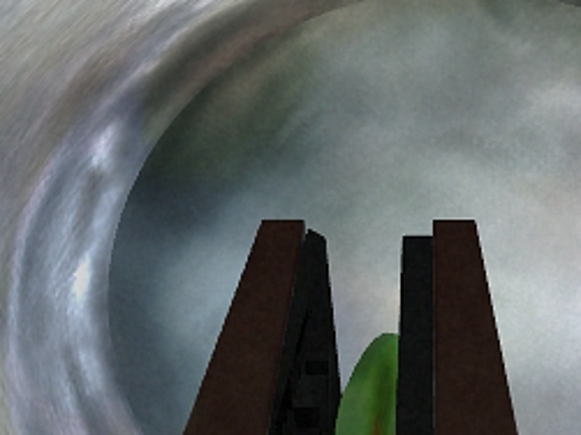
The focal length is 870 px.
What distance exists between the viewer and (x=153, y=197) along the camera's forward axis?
161 millimetres

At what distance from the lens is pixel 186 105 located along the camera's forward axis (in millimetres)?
153

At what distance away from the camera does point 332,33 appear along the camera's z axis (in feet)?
0.474

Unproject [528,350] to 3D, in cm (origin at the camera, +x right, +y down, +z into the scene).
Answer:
(4.6, 2.6, 16.6)

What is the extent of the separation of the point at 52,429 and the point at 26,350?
0.69 inches

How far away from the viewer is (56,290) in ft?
0.545

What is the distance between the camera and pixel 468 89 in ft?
0.478

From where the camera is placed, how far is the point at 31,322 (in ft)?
0.541

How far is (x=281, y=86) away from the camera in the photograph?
0.149m

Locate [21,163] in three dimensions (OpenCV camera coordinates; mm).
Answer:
(-41, -9, 144)

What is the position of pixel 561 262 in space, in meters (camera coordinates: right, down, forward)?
(0.050, 0.009, 0.157)

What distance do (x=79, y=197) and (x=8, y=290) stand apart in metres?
0.019

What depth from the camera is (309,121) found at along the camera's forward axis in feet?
0.497

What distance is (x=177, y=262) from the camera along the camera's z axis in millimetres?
166

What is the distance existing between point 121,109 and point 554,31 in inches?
2.90
